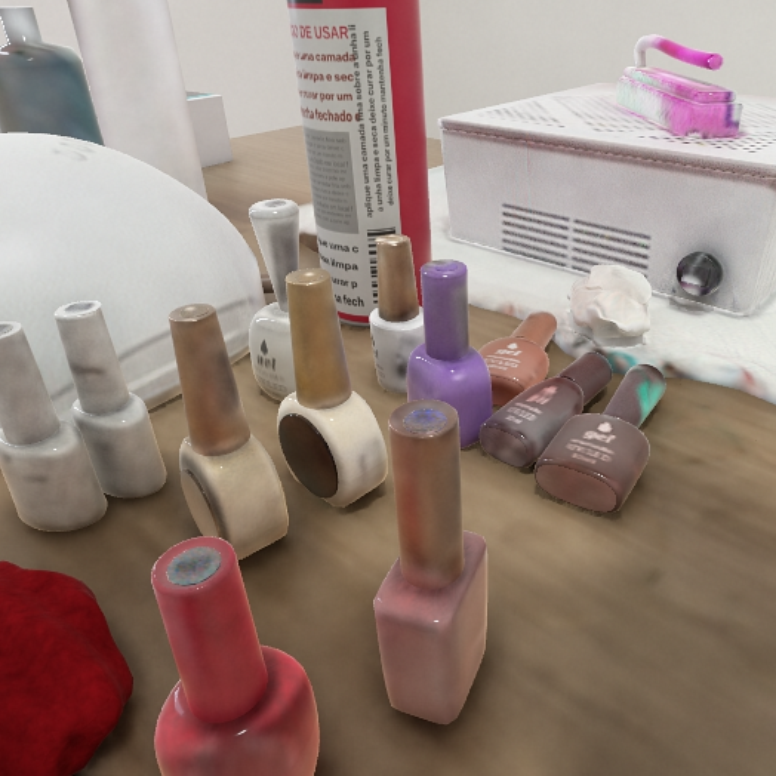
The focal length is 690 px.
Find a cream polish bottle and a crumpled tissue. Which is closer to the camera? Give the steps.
Cream polish bottle: pixel (245, 514), depth ~ 20.8 cm
Crumpled tissue: pixel (591, 298), depth ~ 32.7 cm
Depths: 20.8 < 32.7
Closer: cream polish bottle
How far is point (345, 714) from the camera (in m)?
0.173
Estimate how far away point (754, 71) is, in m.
0.998
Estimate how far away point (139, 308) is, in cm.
28.5
